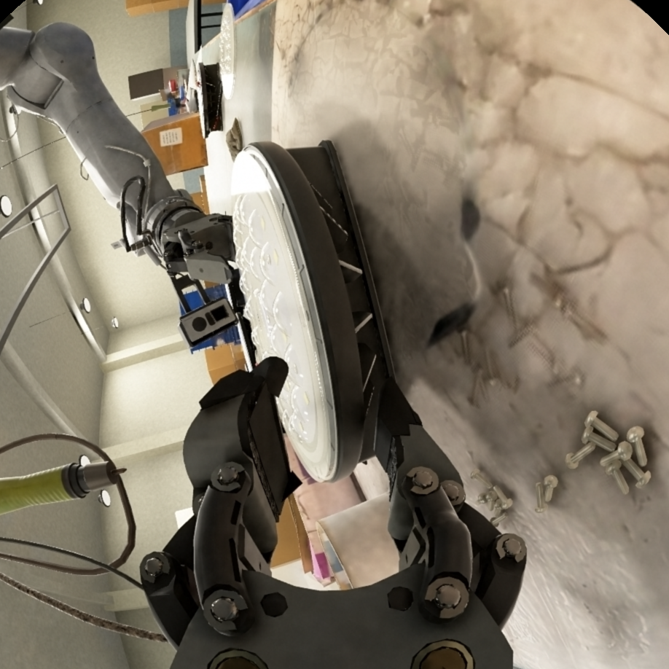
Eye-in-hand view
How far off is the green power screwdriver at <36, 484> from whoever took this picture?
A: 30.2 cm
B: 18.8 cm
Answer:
B: 18.8 cm
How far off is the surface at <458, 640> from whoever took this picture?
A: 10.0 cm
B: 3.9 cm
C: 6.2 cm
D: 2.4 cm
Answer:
B: 3.9 cm
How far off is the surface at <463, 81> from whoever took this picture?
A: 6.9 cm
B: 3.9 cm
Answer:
A: 6.9 cm
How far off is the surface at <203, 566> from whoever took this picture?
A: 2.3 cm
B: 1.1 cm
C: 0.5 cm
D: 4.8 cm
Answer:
D: 4.8 cm
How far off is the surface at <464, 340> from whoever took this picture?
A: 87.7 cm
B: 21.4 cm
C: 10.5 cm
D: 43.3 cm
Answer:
C: 10.5 cm
